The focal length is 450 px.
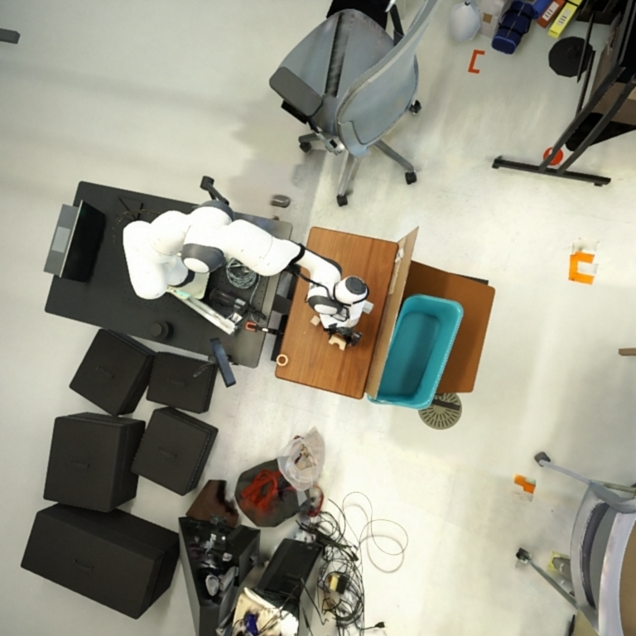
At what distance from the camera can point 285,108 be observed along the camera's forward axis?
2.126 meters

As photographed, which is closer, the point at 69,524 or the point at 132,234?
the point at 132,234

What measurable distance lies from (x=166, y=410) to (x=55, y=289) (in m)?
0.867

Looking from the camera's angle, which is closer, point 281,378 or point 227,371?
point 227,371

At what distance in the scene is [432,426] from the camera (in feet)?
7.573

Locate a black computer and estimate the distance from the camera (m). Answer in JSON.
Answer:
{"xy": [281, 565], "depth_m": 2.090}

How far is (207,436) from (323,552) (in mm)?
850

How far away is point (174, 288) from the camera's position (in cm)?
170.3

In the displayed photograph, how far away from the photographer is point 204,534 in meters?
2.238

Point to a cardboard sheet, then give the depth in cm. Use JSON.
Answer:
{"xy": [396, 296], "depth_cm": 157.1}

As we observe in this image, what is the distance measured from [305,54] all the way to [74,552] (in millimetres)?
2635

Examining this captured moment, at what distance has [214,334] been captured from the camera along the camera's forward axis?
5.961ft

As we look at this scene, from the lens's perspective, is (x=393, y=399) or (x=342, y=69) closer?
(x=393, y=399)

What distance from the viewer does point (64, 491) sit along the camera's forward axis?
2355 millimetres

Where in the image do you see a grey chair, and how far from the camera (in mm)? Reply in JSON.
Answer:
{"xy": [372, 79], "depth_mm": 1401}

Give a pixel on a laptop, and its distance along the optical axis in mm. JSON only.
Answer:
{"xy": [80, 220], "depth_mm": 1749}

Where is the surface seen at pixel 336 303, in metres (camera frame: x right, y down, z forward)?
(0.056, -0.043, 1.344)

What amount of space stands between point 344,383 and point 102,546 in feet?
5.139

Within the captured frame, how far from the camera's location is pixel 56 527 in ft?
7.443

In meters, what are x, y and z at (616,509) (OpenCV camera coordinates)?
(1.090, 0.700, 1.637)

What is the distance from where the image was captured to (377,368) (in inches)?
62.21
